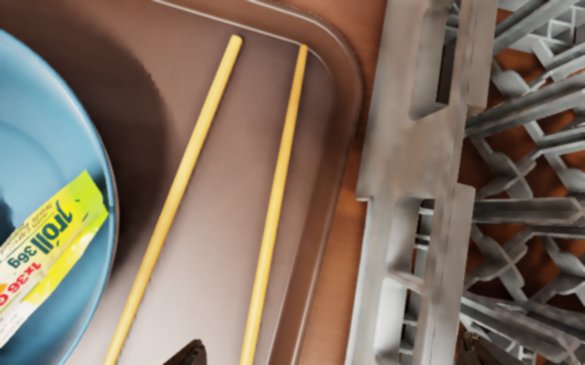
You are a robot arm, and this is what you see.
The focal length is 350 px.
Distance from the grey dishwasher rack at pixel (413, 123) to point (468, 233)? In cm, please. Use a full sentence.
Measured point to point, point (468, 233) and the grey dishwasher rack at pixel (413, 123) are 6.0 cm apart.
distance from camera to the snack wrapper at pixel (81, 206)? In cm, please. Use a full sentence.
The snack wrapper at pixel (81, 206) is at a depth of 16.2 cm.
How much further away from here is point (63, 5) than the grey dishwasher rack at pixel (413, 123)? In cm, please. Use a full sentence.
Along the optical axis, point (63, 5) lies beyond the grey dishwasher rack at pixel (413, 123) by 4.6 cm.
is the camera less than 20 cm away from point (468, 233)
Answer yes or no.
Yes
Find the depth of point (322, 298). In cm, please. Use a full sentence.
From the viewpoint of this photo, point (322, 298) is 21.6 cm away.
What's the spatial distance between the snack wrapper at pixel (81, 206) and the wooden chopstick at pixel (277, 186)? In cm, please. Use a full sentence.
A string stretched from the snack wrapper at pixel (81, 206) to the wooden chopstick at pixel (277, 186) would measure 10.0 cm.
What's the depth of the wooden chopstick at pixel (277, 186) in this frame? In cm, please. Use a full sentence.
The z-distance from the camera to the wooden chopstick at pixel (277, 186) is 20.6 cm.
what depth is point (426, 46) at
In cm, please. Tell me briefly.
The camera sees point (426, 46) at a depth of 17.0 cm.
